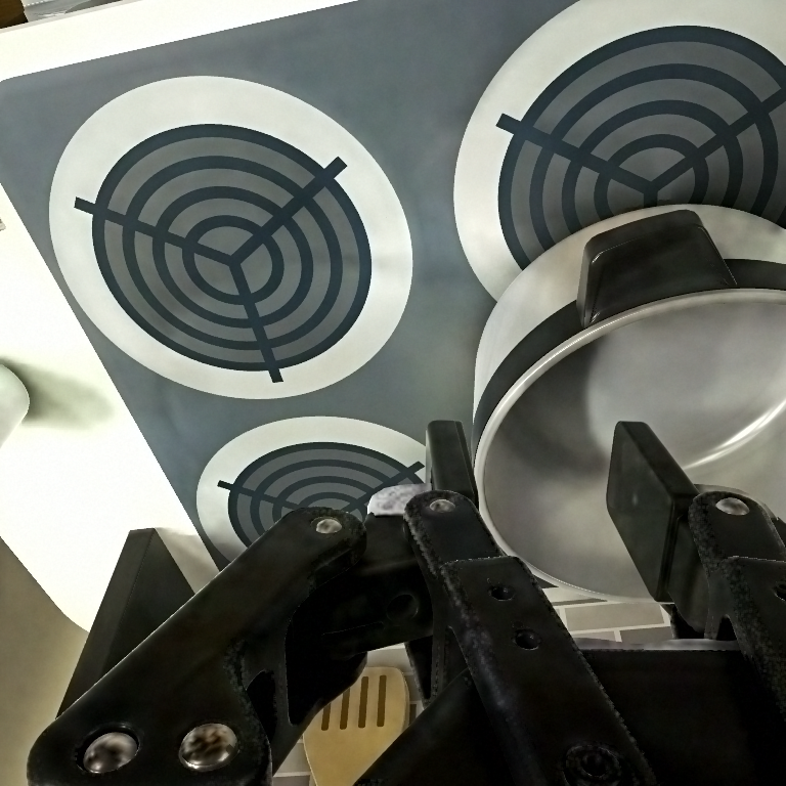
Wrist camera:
Which direction and how far sideways to align the fingertips with the spot at pixel (491, 59)? Tell me briefly.
Roughly 0.5 cm left for the spot at pixel (491, 59).
What is the two-direction offset between the gripper axis and the spot at pixel (135, 113)? Tell me briefly.
Move 10.6 cm left and 7.2 cm up to align with the spot at pixel (135, 113).
am i left of the spot at pixel (339, 273)
no
